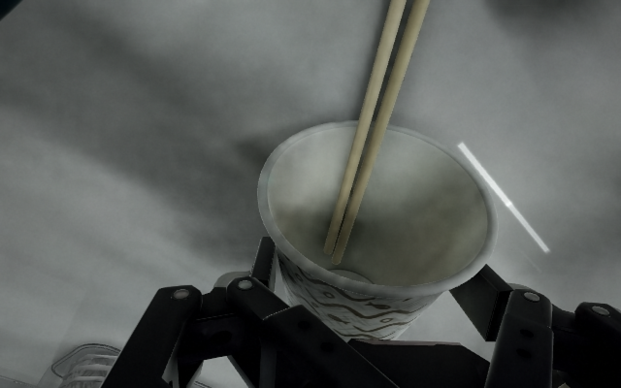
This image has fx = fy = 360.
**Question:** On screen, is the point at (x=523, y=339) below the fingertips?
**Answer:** Yes.

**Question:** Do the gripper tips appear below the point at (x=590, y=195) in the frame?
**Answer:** Yes.

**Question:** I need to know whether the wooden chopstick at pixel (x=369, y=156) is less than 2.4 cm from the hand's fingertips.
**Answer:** no

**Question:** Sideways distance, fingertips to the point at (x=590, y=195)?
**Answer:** That's 13.1 cm right.

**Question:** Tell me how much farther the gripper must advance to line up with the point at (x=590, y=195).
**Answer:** Around 2.7 cm to go.

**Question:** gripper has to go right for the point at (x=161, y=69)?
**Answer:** no

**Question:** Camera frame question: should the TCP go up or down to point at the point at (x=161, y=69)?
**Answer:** Camera frame says up.

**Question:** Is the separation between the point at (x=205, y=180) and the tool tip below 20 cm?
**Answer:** yes

